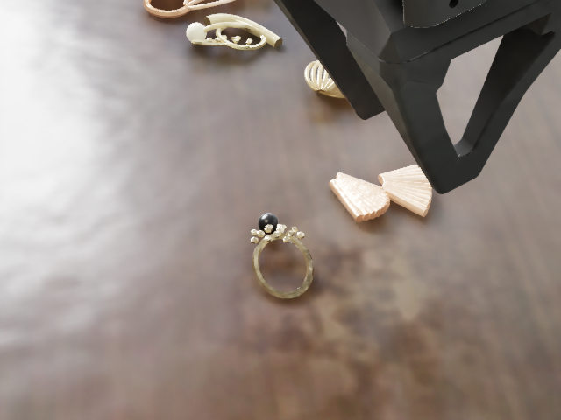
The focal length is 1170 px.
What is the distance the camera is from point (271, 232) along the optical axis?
14.06 inches

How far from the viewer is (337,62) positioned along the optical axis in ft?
1.137

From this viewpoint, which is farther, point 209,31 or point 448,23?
point 209,31

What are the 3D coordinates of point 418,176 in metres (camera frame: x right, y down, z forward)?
(0.045, -0.011, 0.378)

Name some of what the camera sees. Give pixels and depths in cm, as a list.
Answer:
- gold jewelry (219,24): 43.6 cm
- rose gold shell earring (375,201): 36.6 cm
- rose gold wire earring (194,2): 45.4 cm

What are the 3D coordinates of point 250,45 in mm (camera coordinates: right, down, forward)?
(-11, -61, 434)

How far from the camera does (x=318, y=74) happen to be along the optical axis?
41.1 centimetres

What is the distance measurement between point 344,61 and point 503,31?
3.05 inches

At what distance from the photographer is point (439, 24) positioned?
0.267m

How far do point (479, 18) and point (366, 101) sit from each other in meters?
0.093

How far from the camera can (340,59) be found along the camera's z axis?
0.347m

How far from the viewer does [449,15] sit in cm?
25.3

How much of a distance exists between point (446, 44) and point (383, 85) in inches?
0.73

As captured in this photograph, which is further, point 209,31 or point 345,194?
point 209,31

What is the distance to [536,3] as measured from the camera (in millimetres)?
279

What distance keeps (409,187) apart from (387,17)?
11.7cm

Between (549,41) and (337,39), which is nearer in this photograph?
(549,41)

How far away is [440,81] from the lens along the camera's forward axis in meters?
0.283
